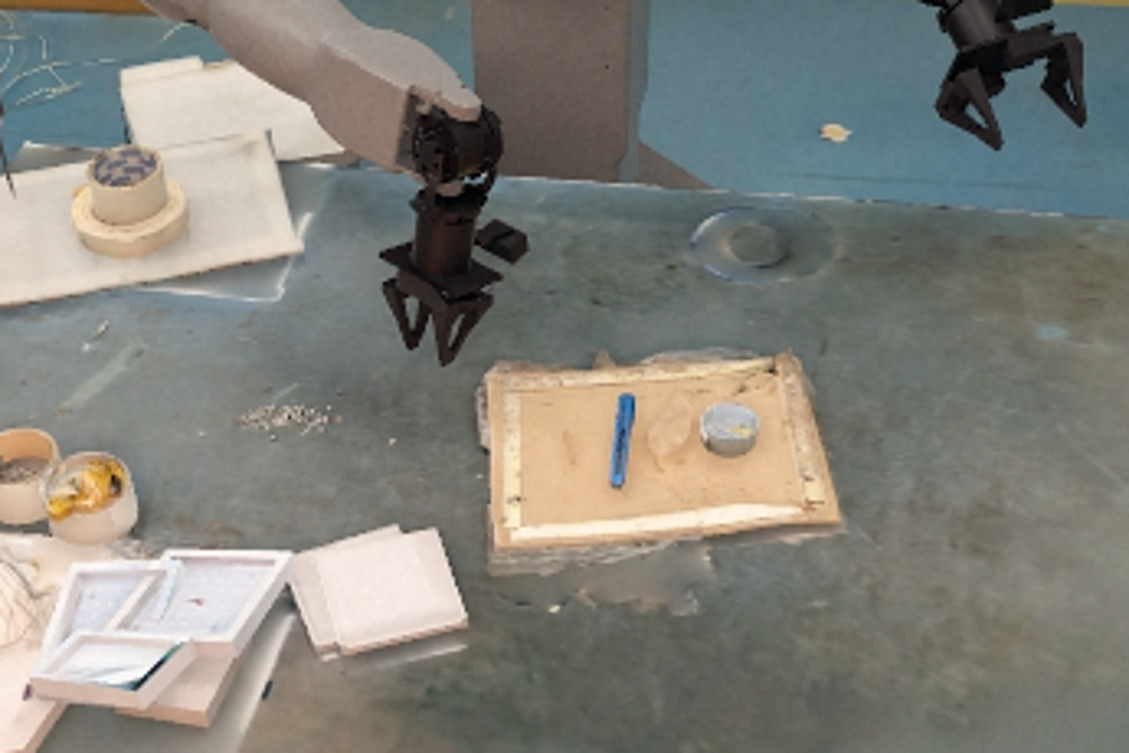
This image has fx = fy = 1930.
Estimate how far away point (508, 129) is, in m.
2.325
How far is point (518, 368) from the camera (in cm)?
197.2
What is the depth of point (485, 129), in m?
1.752
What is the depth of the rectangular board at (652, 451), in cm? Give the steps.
Actual span ≈ 31.3 cm
Endpoints: (490, 472), (818, 431)
Span in pixels = √((818 − 490)² + (472 − 431)²) = 331 px
Distance from the camera = focal length × actual span / span in pixels = 1930 × 31.3 / 331 = 182.5 cm
